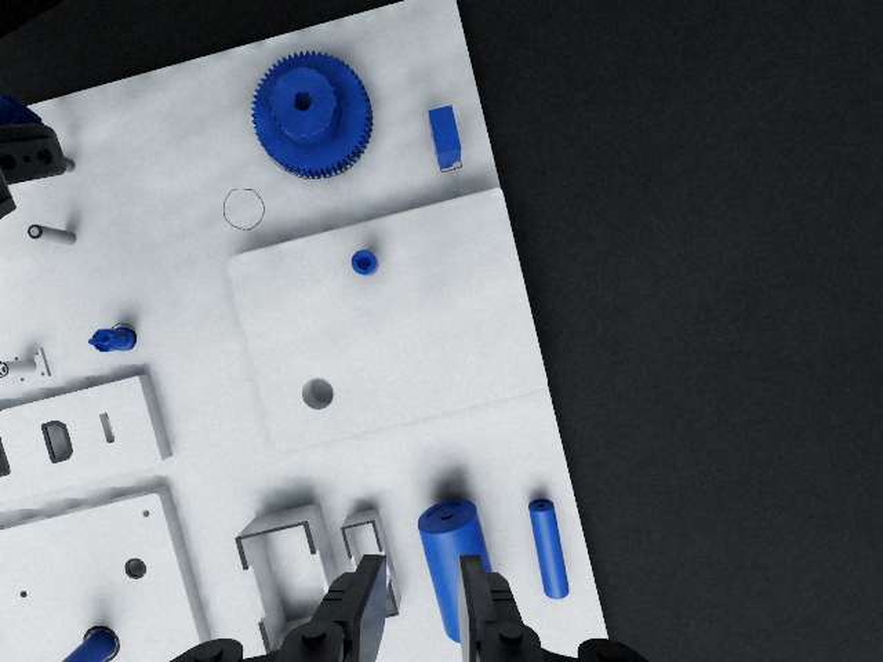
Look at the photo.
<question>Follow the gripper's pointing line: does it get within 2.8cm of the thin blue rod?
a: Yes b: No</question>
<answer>b</answer>
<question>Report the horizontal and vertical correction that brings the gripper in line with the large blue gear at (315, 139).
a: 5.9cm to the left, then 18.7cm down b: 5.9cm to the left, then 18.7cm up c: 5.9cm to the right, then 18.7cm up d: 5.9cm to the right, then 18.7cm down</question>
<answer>b</answer>
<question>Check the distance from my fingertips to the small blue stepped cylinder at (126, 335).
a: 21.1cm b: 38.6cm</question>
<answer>a</answer>
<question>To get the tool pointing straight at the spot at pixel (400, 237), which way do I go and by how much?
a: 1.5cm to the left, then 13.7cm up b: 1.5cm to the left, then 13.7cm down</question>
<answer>a</answer>
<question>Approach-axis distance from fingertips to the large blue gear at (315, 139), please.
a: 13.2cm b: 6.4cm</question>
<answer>b</answer>
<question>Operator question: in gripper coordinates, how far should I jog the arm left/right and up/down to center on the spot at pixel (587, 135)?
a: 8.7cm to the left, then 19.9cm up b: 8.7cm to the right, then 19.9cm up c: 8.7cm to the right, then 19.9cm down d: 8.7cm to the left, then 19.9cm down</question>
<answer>b</answer>
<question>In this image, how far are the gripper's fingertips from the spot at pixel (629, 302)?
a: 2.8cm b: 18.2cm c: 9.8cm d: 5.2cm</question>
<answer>b</answer>
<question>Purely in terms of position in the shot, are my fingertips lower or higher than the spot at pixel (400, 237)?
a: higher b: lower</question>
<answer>b</answer>
